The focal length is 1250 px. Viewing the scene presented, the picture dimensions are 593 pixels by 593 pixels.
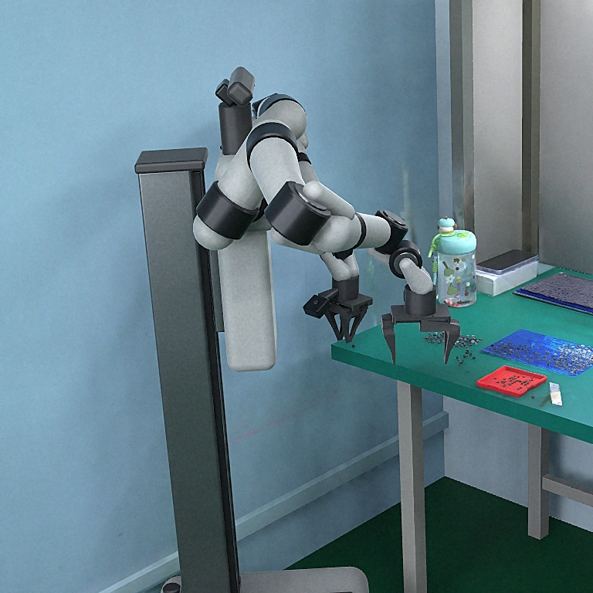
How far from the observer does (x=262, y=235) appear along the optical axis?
2.287 meters

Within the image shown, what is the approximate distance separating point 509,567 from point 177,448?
3.692 ft

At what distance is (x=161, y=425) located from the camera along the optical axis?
2831 mm

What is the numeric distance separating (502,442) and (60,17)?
1736mm

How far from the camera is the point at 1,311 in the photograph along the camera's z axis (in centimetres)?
246.9

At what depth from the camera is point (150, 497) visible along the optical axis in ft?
9.352

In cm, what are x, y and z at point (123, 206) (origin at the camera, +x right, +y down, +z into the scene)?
(-36.3, -18.9, 263.0)

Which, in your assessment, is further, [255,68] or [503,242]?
[503,242]

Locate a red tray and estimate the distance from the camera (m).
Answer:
[504,373], 2.463 m

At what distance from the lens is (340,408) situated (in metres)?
3.263

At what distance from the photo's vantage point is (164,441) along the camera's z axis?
284.6cm

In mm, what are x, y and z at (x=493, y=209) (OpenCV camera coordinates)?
(466, -206, 2964)

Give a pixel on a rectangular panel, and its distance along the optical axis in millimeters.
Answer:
(569, 290), 2861 millimeters

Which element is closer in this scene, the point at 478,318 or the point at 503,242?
the point at 478,318

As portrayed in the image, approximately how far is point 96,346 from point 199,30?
71.1 centimetres

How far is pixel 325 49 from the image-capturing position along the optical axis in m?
2.957

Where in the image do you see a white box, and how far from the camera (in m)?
(498, 285), 2.893 m

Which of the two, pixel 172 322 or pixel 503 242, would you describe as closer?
pixel 172 322

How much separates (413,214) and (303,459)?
2.328 feet

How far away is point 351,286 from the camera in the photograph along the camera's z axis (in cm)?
257.5

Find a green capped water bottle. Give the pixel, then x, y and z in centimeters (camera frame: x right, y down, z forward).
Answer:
[459, 293], at (36.9, -0.6, 281.9)

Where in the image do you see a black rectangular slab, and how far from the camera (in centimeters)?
[506,266], 292.3 centimeters
